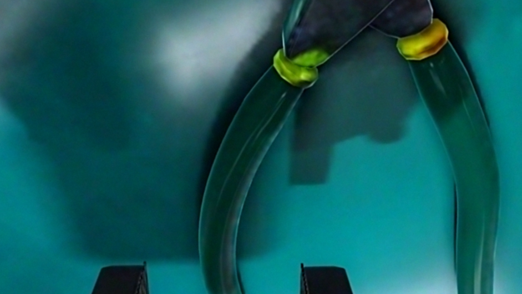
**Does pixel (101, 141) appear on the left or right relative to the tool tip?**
left

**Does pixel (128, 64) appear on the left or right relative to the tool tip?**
left

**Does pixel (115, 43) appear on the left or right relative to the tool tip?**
left

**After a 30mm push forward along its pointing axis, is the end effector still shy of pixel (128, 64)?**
no

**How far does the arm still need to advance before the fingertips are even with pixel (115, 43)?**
1.0cm

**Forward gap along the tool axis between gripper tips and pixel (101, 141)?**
1.9cm

